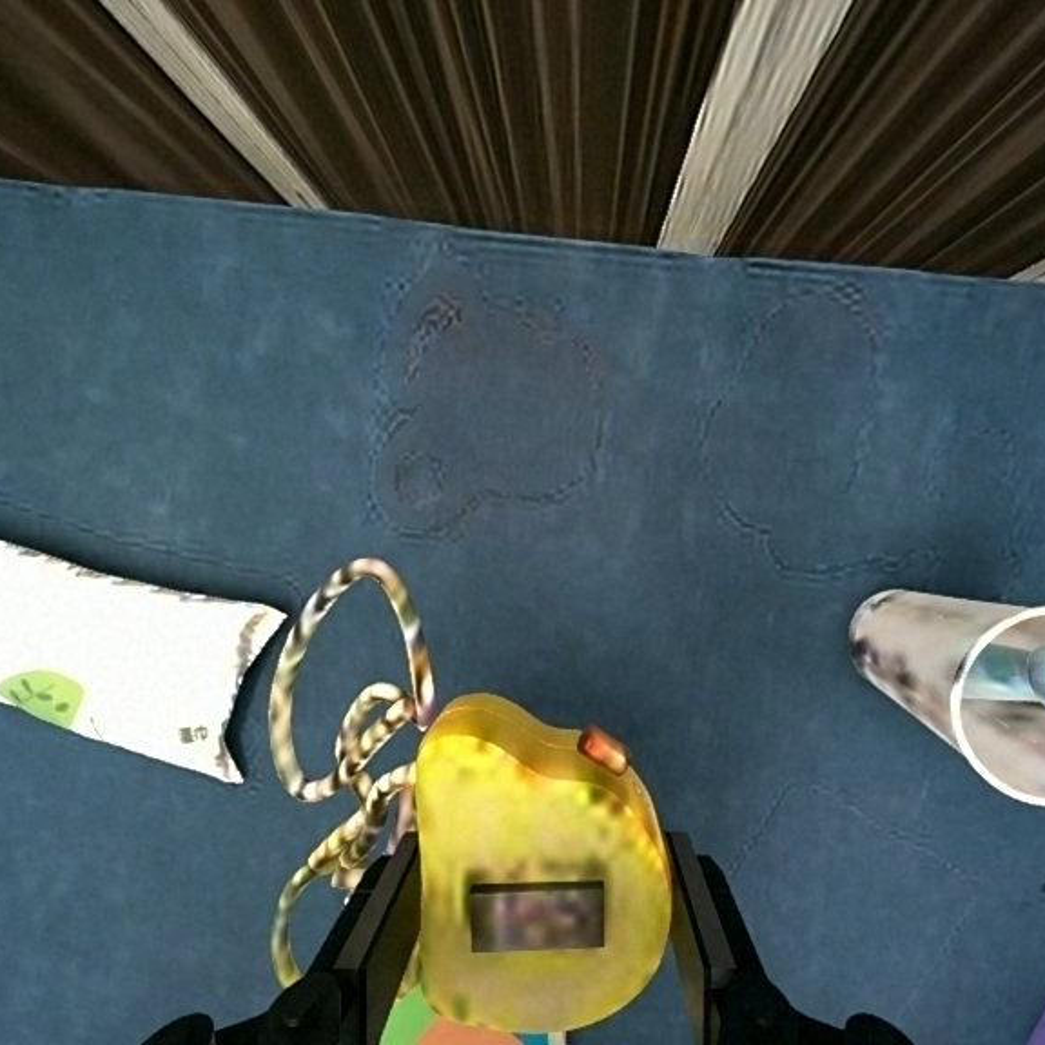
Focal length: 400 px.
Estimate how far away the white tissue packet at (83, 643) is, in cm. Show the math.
Physical size ≈ 8.5 cm
Edges: (60, 725), (103, 573)
Size in the image = √((103 - 60)² + (725 - 573)²) = 158 px
Distance from the camera = focal length × physical size / size in the image = 400 × 8.5 / 158 = 21.5 cm
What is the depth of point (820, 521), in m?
0.236
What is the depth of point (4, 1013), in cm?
24.5
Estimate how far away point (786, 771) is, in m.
0.239
